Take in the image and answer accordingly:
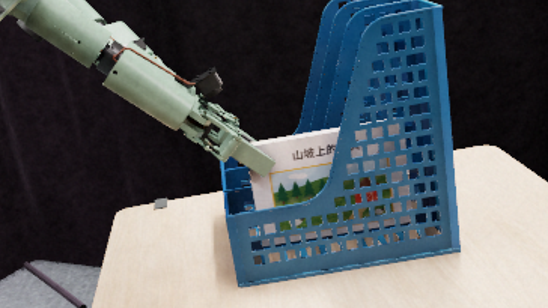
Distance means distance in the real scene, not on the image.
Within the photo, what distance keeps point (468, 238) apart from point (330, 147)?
20.1cm

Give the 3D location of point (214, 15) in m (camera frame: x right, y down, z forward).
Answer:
(-0.164, -0.378, 2.035)

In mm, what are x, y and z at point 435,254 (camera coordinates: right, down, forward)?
(182, 115, 863)

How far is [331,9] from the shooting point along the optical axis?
1021 millimetres

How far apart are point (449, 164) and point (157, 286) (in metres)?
0.37

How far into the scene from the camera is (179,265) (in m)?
0.94

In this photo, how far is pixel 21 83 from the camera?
2.35m

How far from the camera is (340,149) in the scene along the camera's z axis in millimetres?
818

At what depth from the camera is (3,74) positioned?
2364 millimetres

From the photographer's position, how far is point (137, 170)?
227.4cm

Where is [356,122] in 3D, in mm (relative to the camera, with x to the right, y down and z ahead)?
(87, -34, 811)

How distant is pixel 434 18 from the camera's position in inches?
30.88

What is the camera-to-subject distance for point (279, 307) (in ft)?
2.63

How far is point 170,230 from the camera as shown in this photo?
1.05m
